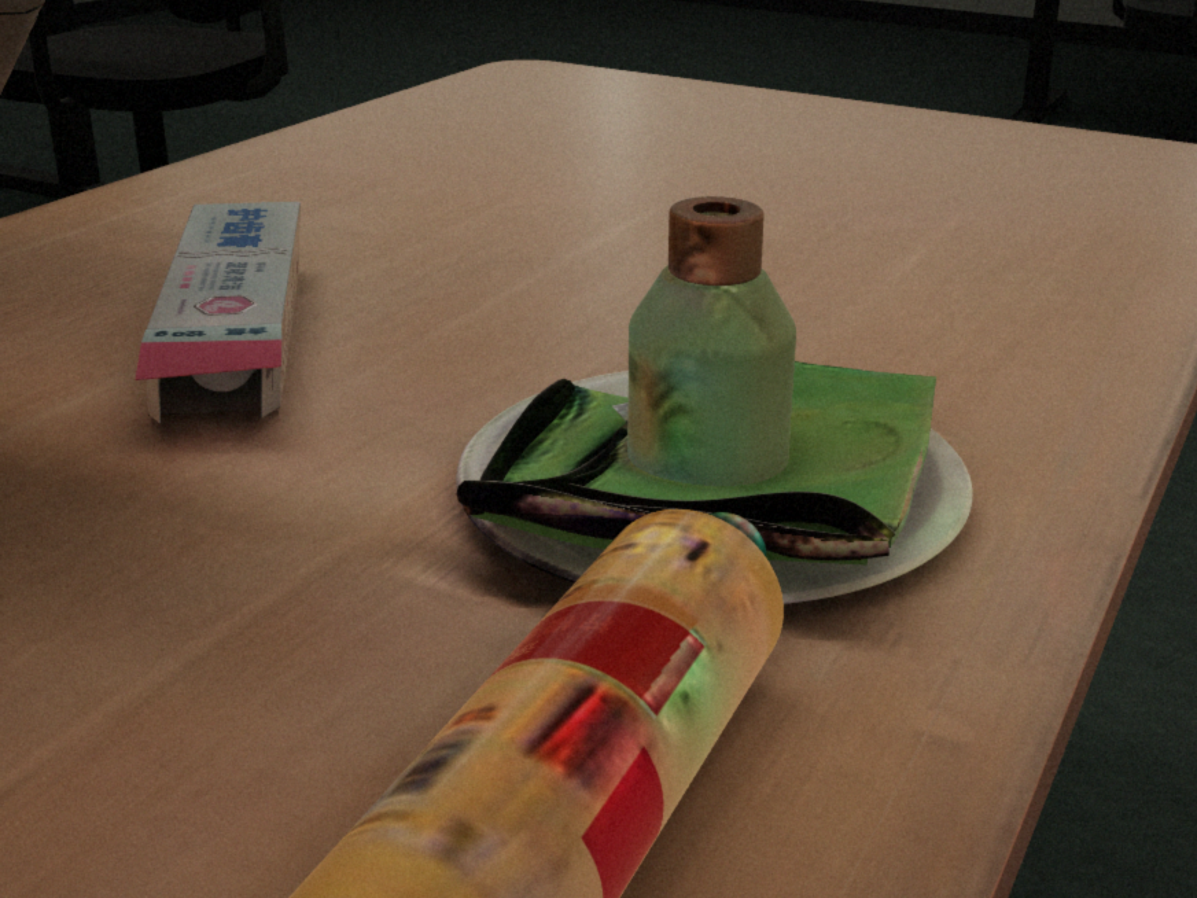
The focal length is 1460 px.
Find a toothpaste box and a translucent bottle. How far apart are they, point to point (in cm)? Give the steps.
Toothpaste box: pixel (209, 283), depth ~ 68.3 cm
Translucent bottle: pixel (693, 416), depth ~ 54.4 cm
Offset across the image ~ 23.6 cm
Depth offset = 68.3 - 54.4 = 13.9 cm
Straight-line distance = sqrt(offset across the image**2 + depth offset**2) = sqrt(23.6**2 + 13.9**2) = 27.4 cm
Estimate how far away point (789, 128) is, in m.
1.17
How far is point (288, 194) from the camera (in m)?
0.96
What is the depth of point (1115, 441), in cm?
65.5
